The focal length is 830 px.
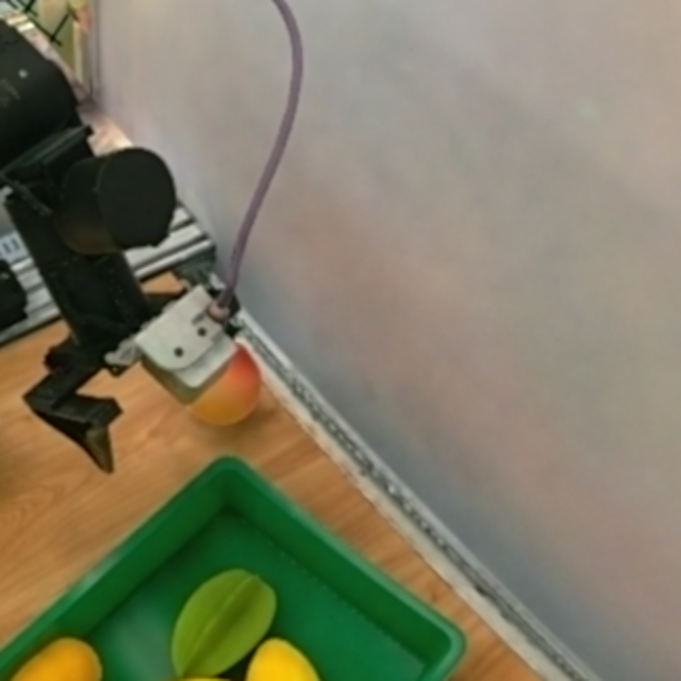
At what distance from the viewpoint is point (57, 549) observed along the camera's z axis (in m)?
0.655

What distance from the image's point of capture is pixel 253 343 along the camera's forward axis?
880 mm

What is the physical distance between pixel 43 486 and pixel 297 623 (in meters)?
0.247

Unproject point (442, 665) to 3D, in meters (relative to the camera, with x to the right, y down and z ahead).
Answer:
(0.068, 0.236, 0.571)

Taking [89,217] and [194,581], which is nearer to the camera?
[89,217]

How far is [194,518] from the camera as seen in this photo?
26.06 inches

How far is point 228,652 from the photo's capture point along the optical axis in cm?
58.5

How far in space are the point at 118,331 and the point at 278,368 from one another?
0.382 metres

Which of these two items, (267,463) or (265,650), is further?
(267,463)

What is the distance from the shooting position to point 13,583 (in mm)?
630

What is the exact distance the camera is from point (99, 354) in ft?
1.639

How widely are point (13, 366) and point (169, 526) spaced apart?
0.824ft

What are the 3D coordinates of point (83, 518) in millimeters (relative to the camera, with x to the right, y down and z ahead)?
(-221, 150, 677)

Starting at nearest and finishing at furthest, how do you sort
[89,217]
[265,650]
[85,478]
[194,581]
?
1. [89,217]
2. [265,650]
3. [194,581]
4. [85,478]

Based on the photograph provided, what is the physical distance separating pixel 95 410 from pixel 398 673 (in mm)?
321

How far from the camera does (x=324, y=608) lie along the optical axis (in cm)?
65.2

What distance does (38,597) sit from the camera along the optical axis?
0.626 m

